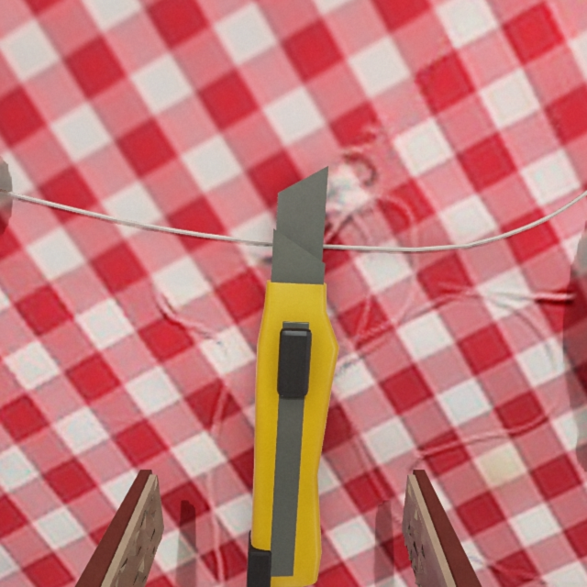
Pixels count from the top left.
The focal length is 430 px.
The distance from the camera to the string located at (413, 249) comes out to 0.17 m.
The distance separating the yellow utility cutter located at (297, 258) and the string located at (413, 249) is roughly 0.05 m.
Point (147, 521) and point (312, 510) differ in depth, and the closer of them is point (147, 521).
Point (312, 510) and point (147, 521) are 0.07 m apart.
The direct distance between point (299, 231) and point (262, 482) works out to 0.10 m.
